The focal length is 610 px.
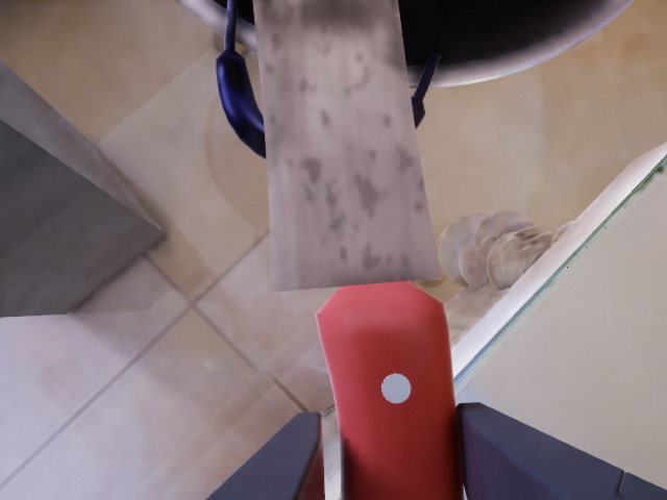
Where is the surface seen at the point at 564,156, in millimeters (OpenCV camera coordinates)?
(286, -116, 751)

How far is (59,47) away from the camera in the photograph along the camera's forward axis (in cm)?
69.7

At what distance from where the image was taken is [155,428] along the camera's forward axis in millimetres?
670

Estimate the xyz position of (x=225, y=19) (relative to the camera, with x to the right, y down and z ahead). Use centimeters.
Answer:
(-5.6, -11.9, 31.3)

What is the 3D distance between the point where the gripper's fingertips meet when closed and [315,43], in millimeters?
72

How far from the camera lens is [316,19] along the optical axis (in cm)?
11.1

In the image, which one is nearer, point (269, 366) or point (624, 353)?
point (624, 353)

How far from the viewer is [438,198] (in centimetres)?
72.8

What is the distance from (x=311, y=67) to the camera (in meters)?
0.111

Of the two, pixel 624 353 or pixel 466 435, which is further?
pixel 624 353

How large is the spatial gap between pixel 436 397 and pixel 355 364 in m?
0.014

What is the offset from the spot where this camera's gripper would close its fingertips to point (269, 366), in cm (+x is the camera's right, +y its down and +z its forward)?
(-8.1, 9.9, 58.3)

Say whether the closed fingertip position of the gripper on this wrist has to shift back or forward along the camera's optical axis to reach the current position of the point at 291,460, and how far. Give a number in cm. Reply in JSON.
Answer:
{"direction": "back", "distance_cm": 2.6}

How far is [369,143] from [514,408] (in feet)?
0.531

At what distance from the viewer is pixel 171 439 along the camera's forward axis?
671mm

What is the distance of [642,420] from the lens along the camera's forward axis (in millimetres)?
240

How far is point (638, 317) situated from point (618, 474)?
19.4 cm

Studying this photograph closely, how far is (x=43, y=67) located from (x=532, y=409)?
2.200 ft

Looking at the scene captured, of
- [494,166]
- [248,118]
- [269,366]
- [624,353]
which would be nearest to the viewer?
[624,353]

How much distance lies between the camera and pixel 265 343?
0.691 m

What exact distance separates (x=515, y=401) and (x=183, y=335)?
509 millimetres

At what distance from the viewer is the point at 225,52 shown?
1.000 feet

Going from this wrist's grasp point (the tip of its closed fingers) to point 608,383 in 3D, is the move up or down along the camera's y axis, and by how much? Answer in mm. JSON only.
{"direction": "down", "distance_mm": 20}

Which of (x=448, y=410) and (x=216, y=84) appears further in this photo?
(x=216, y=84)

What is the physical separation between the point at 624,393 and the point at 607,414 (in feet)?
0.036

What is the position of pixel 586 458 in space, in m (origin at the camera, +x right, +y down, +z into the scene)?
(0.032, 0.026, 0.076)

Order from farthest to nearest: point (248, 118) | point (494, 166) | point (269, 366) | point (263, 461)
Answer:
point (494, 166) > point (269, 366) > point (248, 118) > point (263, 461)
